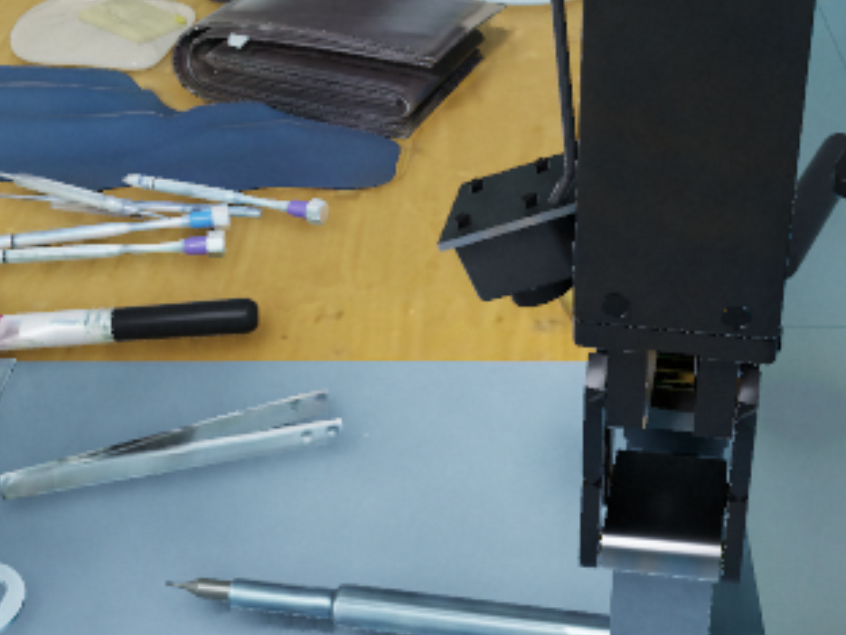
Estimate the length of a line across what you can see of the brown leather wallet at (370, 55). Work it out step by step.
Actual size ≈ 12.2 cm
Edges: (198, 22), (468, 75)
Apparent size = √((468 - 198)² + (75 - 22)²) = 275 px
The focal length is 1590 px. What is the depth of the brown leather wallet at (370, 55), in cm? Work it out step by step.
Distance = focal length · actual size / apparent size = 1590 · 12.2 / 275 = 70.5 cm
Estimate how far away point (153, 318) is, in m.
0.532
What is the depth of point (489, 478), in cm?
48.2
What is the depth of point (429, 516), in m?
0.466
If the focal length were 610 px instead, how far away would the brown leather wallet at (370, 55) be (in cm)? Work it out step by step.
Distance = focal length · actual size / apparent size = 610 · 12.2 / 275 = 27.1 cm
